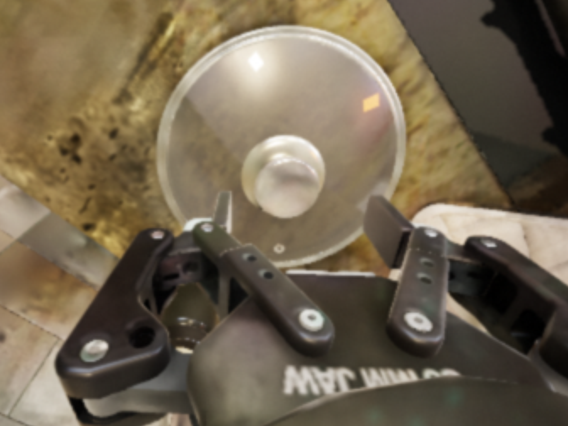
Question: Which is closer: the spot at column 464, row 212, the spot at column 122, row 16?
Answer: The spot at column 122, row 16

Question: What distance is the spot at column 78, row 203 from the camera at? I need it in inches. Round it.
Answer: ~9 inches

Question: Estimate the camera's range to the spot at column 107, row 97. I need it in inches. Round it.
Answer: ~8 inches

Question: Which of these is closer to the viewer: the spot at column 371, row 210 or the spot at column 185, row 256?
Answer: The spot at column 185, row 256

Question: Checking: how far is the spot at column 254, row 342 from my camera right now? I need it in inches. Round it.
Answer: ~3 inches

